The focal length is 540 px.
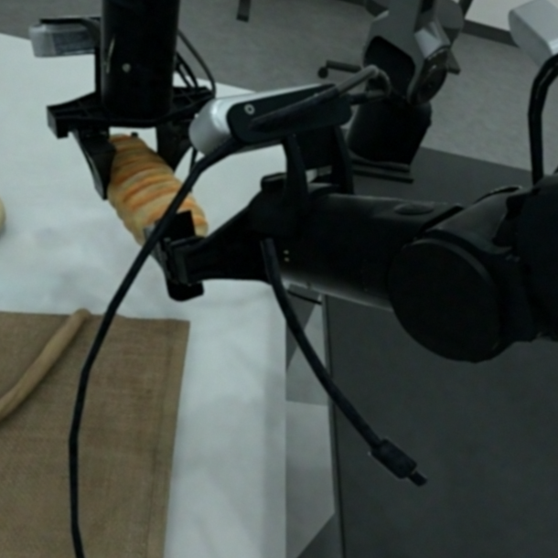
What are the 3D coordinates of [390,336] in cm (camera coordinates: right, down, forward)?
(11.2, 5.7, 53.8)

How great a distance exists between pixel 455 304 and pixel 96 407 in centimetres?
37.2

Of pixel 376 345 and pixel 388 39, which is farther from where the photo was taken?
pixel 388 39

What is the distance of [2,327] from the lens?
0.511m

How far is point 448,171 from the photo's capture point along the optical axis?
791 millimetres

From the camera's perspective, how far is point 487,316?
0.200m

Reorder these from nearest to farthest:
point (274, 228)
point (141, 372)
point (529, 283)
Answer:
1. point (529, 283)
2. point (274, 228)
3. point (141, 372)

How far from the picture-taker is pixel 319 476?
103.2cm

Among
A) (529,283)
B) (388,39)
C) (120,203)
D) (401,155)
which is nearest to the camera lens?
(529,283)

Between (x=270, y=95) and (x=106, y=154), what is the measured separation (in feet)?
0.692

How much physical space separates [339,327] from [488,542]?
221 millimetres

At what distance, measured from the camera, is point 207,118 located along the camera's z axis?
269mm

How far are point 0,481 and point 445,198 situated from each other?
0.612 metres

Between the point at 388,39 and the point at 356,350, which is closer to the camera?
the point at 356,350

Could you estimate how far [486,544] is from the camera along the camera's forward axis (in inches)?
16.19

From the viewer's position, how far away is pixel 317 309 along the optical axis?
5.508 feet

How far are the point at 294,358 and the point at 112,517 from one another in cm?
111.9

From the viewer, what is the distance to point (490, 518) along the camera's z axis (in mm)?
427

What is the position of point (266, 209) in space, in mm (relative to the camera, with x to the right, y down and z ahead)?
(-7, -41, 314)

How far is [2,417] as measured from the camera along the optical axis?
44.2cm

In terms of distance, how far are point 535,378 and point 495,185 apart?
0.351 meters

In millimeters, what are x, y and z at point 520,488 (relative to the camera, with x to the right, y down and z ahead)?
(206, 178, 453)

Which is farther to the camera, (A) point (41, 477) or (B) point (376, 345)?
(B) point (376, 345)
